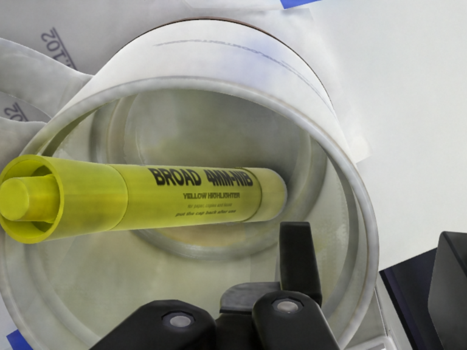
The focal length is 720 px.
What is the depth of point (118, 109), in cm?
23.7
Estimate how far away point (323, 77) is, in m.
0.264
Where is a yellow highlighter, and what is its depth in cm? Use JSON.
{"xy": [186, 203], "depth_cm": 19.2}
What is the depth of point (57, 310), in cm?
18.4
